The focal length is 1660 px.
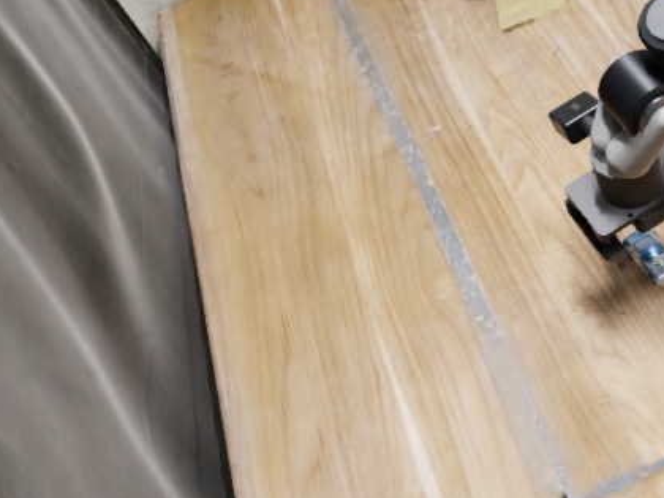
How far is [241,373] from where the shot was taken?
5.395ft

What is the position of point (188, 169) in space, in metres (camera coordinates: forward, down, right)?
(1.999, -0.095, -0.170)

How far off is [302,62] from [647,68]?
83.9 cm

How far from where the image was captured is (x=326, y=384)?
157.0cm

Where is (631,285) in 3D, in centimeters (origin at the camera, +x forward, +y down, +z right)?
(147.9, 3.3, 27.0)

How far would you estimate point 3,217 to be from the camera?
1330 millimetres

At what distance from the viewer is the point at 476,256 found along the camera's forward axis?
1615 mm

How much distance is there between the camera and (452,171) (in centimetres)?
174.5

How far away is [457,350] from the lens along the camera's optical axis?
1.521m

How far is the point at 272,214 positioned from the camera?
1.841m

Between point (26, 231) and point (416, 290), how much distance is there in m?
0.414

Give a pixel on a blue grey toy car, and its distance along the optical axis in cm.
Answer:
(645, 244), 147.9 cm

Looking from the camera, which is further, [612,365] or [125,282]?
[125,282]

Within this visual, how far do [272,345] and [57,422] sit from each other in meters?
0.479

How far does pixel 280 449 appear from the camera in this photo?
152.9cm

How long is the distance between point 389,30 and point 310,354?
0.571 m
